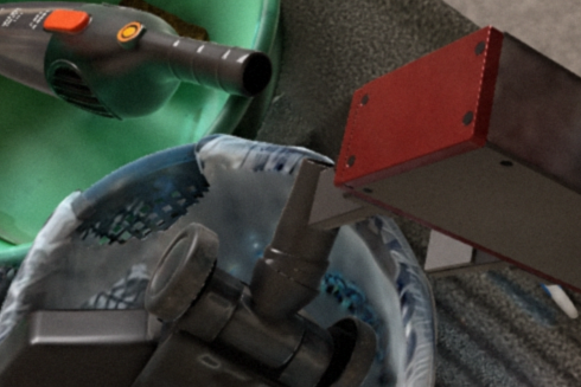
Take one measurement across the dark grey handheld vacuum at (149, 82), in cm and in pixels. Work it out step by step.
True span ≈ 8.6 cm
Edges: (140, 118), (165, 21)
Span in the image = √((165 − 140)² + (118 − 21)²) = 100 px
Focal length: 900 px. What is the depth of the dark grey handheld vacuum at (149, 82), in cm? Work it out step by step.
Depth = focal length × true span ÷ span in the image = 900 × 8.6 ÷ 100 = 77.4 cm
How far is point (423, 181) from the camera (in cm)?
33.0
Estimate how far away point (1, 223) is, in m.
0.876
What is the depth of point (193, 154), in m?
0.569
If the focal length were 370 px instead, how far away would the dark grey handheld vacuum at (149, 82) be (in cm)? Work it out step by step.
Depth = focal length × true span ÷ span in the image = 370 × 8.6 ÷ 100 = 31.8 cm
